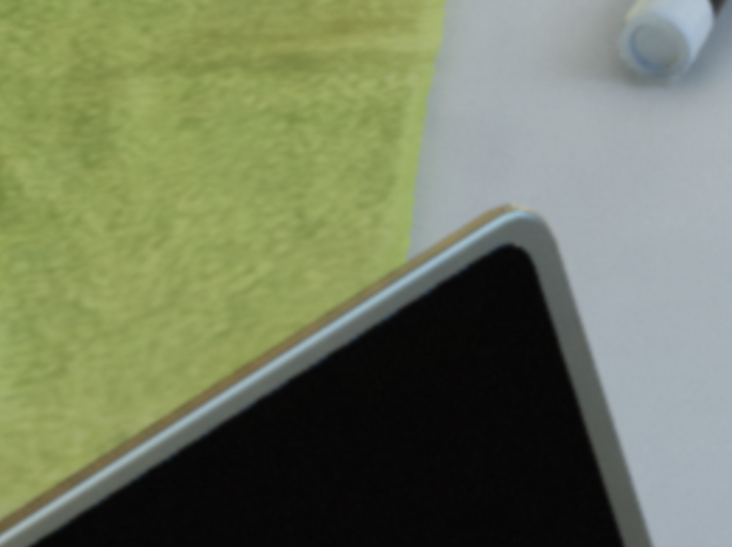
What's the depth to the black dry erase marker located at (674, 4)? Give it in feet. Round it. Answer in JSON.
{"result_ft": 5}
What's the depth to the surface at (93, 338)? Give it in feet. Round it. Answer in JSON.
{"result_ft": 4}
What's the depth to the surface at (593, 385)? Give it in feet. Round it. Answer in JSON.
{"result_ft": 3}
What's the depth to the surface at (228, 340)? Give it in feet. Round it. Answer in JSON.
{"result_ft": 4}
